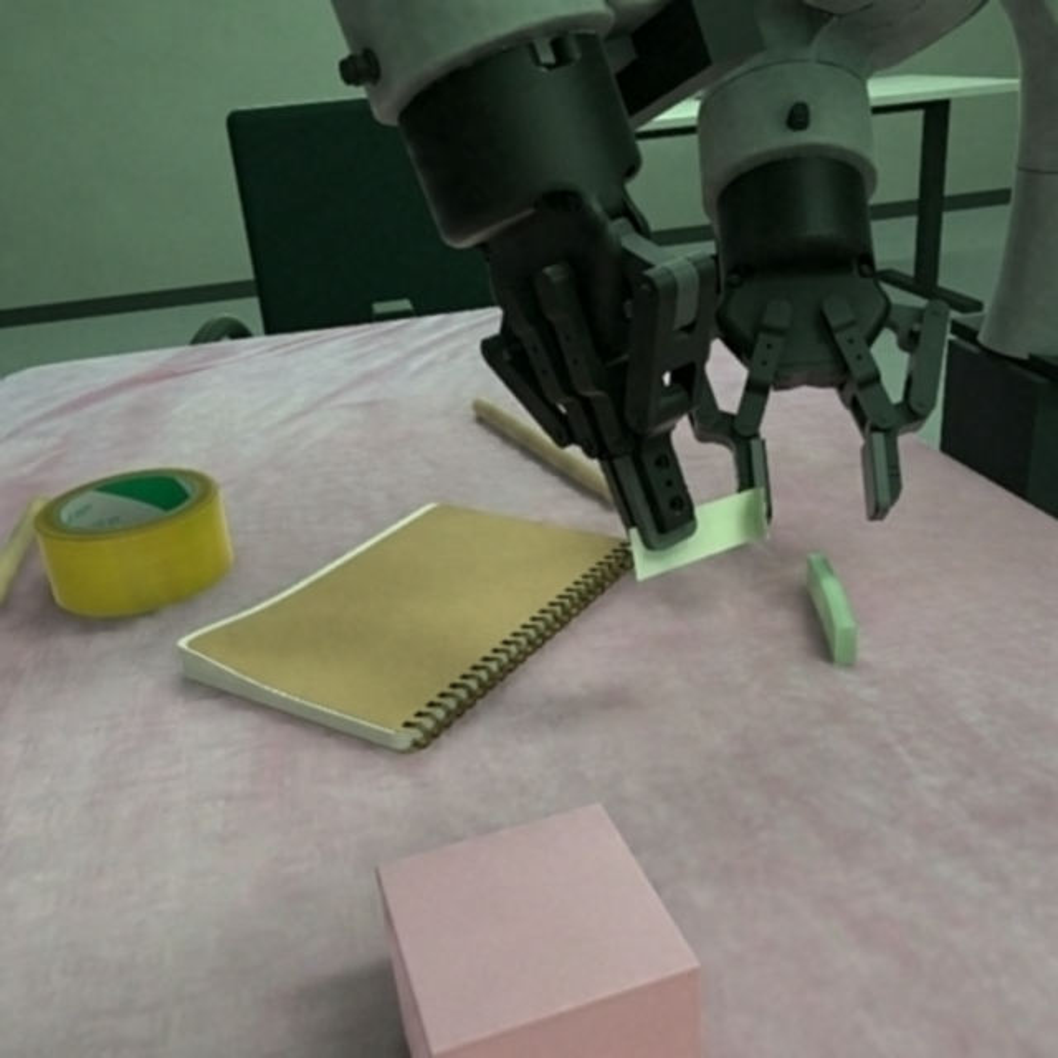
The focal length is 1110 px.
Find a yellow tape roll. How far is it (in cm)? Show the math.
Position in the image: (138, 567)
Edge pixels: (44, 564), (224, 519)
Size in pixels = √((224 - 44)² + (564 - 519)²) = 186 px
Physical size ≈ 10.0 cm
Depth = focal length × physical size / size in pixels = 1110 × 10.0 / 186 = 59.7 cm
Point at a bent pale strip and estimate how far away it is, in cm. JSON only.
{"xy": [739, 524], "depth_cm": 42.5}
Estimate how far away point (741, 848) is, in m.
0.41
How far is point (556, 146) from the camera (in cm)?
35.1
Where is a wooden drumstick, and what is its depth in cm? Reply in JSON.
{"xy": [584, 473], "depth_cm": 72.2}
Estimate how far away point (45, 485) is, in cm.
82.0
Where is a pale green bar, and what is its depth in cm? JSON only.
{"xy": [835, 627], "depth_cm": 50.4}
